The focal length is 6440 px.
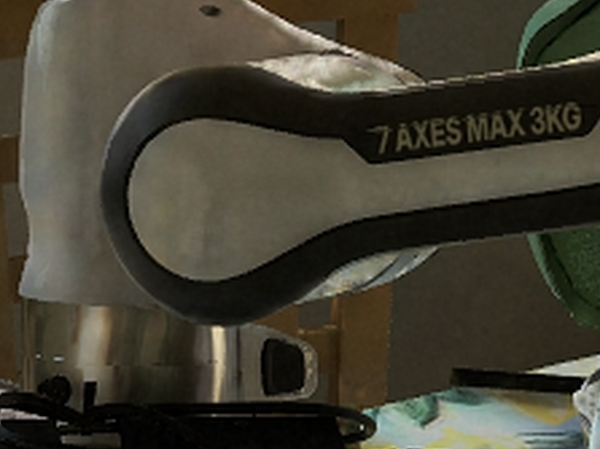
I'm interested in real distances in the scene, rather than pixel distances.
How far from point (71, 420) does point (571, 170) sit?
23.2cm

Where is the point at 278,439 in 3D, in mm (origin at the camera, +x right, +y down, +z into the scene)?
(-8, 84, 2507)

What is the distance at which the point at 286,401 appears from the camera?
98.99 inches

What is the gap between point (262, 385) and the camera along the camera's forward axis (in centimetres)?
260.1

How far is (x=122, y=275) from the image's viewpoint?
2.54m

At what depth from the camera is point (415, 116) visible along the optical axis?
94.71 inches

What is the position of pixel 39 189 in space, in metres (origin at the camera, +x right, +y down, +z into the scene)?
(-0.103, -0.014, 2.553)

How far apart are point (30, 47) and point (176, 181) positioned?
0.16 meters

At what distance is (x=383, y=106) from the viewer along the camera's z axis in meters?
2.41

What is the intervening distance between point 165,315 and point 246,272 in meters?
0.12

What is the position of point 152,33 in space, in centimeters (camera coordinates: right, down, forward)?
(-5.8, -7.5, 253.5)

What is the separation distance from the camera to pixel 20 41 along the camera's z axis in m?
3.47

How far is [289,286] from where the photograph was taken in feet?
7.97

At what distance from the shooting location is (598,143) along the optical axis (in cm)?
238.9

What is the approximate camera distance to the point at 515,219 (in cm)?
240.1
